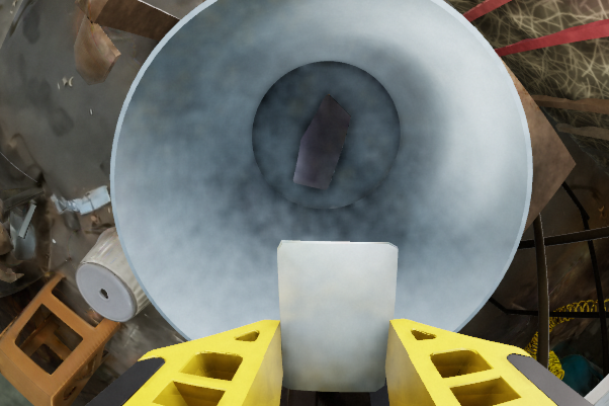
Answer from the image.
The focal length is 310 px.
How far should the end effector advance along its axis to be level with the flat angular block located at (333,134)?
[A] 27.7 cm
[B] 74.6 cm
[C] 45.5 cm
A
